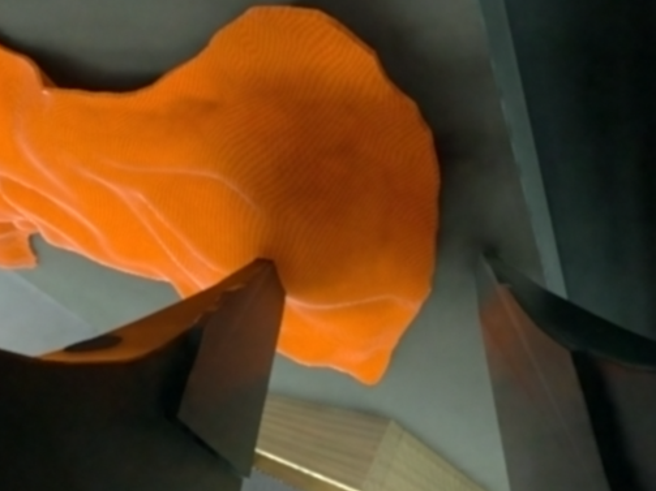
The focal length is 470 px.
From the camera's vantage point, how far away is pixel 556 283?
5.55 inches

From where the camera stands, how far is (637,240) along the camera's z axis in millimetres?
120

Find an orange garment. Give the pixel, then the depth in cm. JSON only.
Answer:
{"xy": [258, 177], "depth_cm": 10.4}

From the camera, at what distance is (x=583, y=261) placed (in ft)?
0.45

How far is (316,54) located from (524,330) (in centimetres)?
6.6

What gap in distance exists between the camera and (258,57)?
92mm

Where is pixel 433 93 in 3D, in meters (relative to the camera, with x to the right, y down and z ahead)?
(0.024, -0.034, 0.100)

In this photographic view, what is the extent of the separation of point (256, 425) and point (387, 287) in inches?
2.22

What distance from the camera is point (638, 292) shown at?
0.445 ft

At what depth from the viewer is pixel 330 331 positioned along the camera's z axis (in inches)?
7.82

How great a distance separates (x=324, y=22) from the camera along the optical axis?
6.9 cm

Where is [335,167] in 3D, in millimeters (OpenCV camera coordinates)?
(3, -17, 102)

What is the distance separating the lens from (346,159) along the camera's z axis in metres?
0.10

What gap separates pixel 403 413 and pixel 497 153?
0.847 feet
